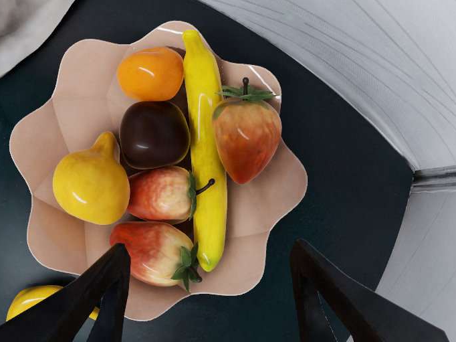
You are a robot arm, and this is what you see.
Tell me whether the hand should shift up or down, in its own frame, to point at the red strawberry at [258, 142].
It's up.
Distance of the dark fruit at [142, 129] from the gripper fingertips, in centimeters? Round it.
11 cm.
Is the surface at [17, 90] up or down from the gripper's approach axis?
Shift up.
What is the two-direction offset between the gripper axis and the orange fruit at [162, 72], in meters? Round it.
Go 0.03 m left and 0.06 m up.
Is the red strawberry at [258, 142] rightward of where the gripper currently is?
Yes.
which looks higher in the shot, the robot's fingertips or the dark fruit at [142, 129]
In the shot, the dark fruit at [142, 129] appears higher than the robot's fingertips.
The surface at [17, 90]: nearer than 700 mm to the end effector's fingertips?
Yes.
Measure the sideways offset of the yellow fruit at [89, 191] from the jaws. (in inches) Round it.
From here, 3 in left.
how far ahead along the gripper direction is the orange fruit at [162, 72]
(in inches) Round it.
4 in in the pointing direction.
